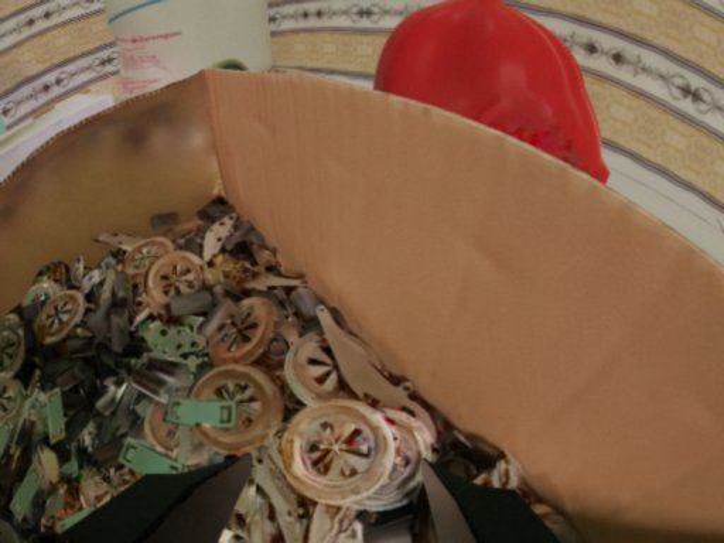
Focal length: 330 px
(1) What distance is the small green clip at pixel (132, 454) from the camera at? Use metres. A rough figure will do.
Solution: It's roughly 0.09 metres from the lens.
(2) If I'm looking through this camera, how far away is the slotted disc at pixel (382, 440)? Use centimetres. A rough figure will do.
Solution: The camera is 10 centimetres from the slotted disc at pixel (382, 440).
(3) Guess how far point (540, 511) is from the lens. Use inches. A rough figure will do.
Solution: I'd say 3 inches.
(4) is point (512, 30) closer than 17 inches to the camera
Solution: yes
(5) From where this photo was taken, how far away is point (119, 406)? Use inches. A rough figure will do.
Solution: I'd say 4 inches.
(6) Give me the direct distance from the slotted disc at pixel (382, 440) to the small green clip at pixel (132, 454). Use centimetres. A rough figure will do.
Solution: My estimate is 10 centimetres.
